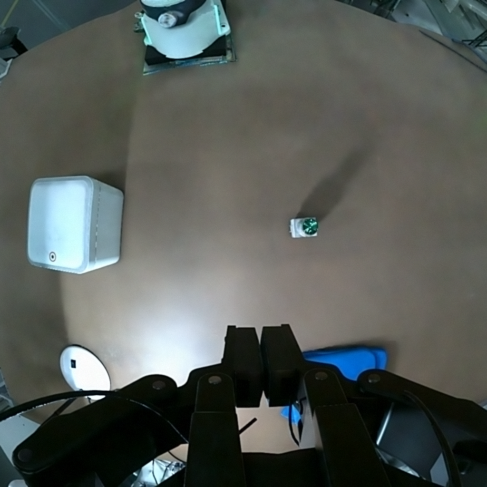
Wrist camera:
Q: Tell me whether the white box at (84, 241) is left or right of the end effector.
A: left
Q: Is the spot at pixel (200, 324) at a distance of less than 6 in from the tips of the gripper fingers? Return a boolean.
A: false
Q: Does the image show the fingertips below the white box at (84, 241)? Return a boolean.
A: true
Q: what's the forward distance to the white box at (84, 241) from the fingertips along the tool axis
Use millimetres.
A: 194
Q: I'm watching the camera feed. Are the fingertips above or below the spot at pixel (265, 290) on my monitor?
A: below
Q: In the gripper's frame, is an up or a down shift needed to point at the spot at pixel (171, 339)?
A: down
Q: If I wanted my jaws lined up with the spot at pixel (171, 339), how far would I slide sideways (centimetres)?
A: left 14.6
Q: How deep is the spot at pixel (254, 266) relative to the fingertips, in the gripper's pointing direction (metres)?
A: 0.308
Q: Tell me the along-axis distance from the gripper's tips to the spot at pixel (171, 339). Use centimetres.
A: 30.6
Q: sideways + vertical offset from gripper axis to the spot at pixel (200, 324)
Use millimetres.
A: left 88, then down 115
